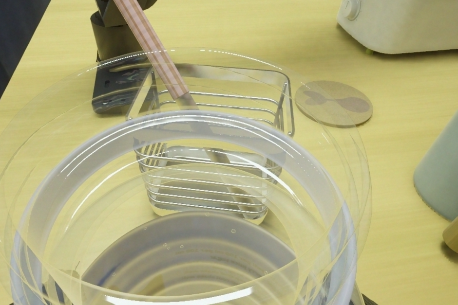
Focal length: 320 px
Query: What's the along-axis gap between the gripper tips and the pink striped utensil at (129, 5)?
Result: approx. 0.174 m
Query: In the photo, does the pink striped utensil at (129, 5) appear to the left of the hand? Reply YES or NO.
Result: YES
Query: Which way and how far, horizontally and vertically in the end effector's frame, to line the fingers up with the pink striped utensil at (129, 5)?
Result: 0.054 m to the left; 0.084 m up
